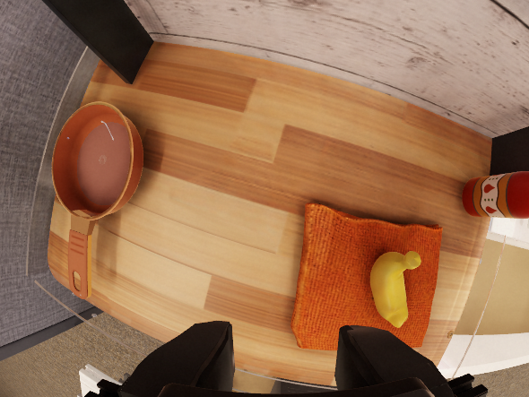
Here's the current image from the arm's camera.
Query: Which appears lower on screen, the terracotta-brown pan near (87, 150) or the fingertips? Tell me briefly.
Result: In the camera image, the fingertips appear lower than the terracotta-brown pan near (87, 150).
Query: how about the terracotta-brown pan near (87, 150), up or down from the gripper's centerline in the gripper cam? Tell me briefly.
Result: Up, as the camera sees it.
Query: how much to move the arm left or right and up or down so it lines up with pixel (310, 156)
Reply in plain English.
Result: Needs 2.0 centimeters right and 8.5 centimeters up to point at pixel (310, 156).
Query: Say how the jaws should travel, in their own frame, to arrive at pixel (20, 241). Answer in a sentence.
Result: Go 26.2 centimeters left, 0.3 centimeters up and 7.9 centimeters forward.
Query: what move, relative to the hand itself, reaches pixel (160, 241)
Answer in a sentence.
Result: You'd move 9.0 centimeters left, 2.2 centimeters up and 9.4 centimeters forward.
